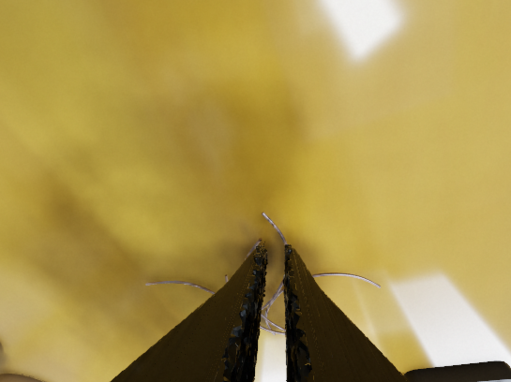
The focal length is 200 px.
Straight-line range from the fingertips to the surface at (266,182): 3.7 cm.
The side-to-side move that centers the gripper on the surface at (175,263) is 5.5 cm left.
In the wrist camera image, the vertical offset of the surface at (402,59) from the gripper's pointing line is 8.0 cm up.
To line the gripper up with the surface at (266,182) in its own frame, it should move 0.4 cm left and 3.6 cm up.
